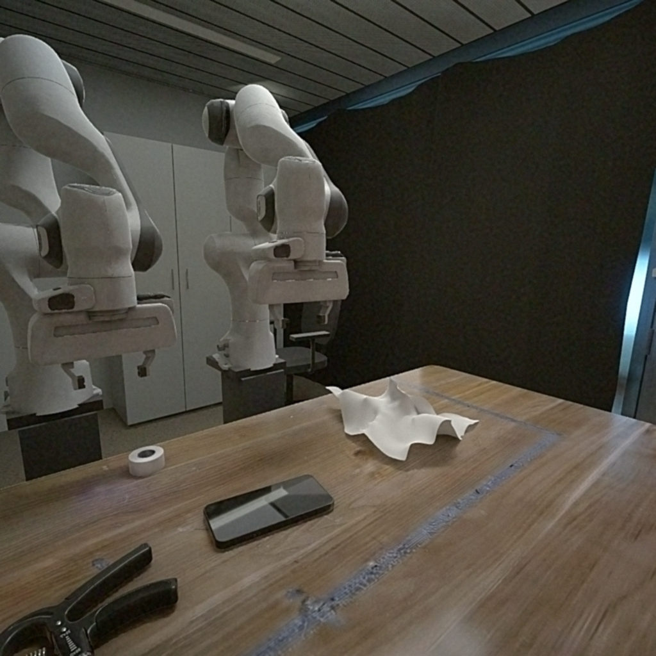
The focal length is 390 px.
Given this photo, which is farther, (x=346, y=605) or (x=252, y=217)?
(x=252, y=217)

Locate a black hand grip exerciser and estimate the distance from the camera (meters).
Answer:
[68, 644], 0.340 meters

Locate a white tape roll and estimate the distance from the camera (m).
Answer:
[144, 465], 0.625 m

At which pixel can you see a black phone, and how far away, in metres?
(303,503), 0.546 metres

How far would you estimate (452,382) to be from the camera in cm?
109.2

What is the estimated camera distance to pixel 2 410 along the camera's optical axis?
0.815 metres

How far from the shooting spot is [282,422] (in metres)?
0.828

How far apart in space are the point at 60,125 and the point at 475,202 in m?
2.130

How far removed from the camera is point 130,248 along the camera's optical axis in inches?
23.28

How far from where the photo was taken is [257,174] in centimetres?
107.2

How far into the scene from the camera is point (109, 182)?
2.267ft

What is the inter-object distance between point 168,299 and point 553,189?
6.598 ft

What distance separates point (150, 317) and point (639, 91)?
2171 mm

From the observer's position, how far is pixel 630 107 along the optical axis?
5.590 ft

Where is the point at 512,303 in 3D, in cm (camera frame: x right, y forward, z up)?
(103.3, 219.7, 13.5)

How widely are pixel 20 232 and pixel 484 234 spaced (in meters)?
2.153

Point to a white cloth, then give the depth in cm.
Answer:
[396, 418], 73.5 cm

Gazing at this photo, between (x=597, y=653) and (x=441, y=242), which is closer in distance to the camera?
(x=597, y=653)

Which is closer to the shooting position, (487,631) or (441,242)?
(487,631)

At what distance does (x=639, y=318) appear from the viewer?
70.54 inches

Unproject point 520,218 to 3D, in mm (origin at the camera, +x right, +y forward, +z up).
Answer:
(1038, 2112, 589)
